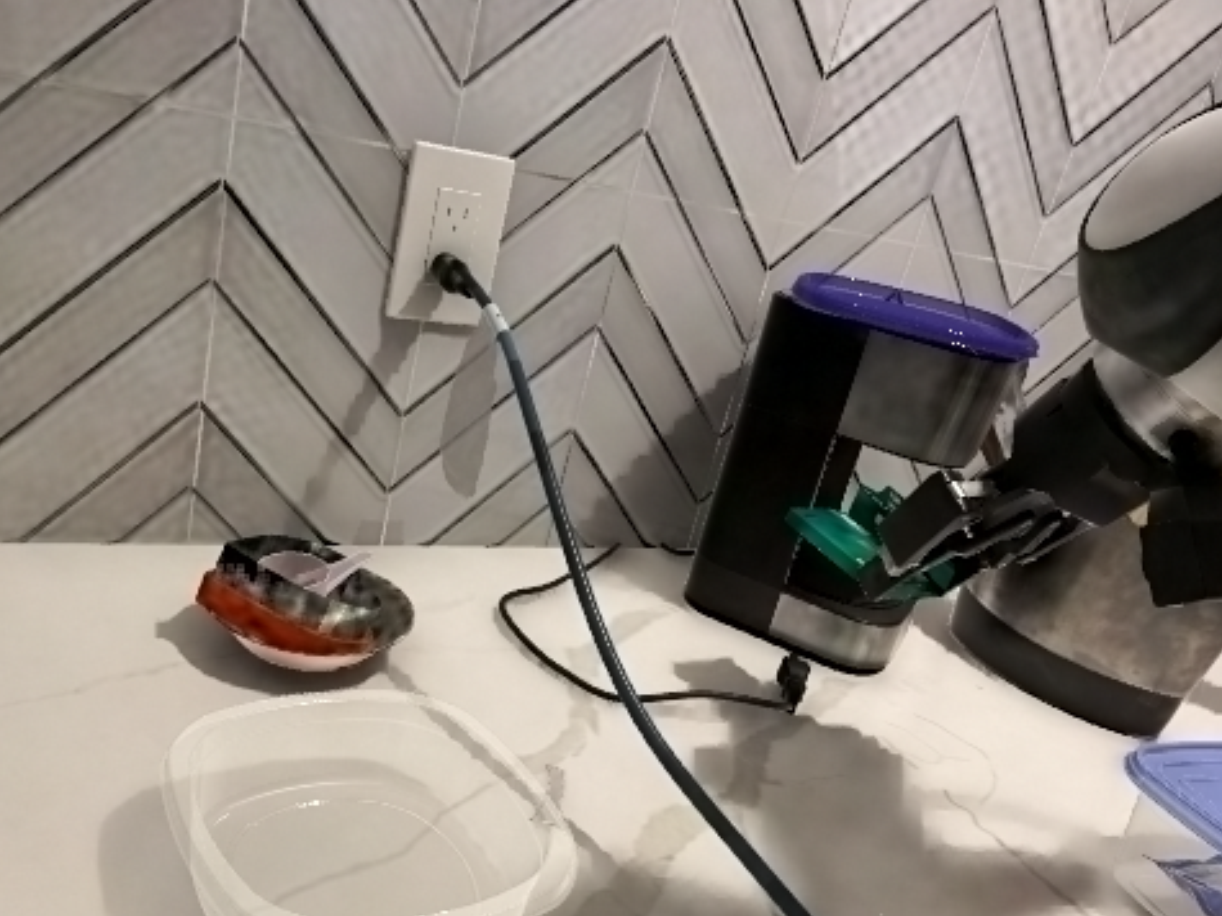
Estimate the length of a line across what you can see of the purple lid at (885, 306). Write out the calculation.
Physical size ≈ 17.0 cm
Edge pixels: (792, 283), (1039, 344)
Size in the image = √((1039 − 792)² + (344 − 283)²) = 254 px
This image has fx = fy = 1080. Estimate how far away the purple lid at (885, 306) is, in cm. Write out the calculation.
Depth = focal length × physical size / size in the image = 1080 × 17.0 / 254 = 72.3 cm
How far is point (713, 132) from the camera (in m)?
0.820
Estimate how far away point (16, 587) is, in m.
0.679
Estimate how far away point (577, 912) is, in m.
0.511
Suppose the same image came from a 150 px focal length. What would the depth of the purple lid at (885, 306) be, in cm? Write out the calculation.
Depth = focal length × physical size / size in the image = 150 × 17.0 / 254 = 10.0 cm
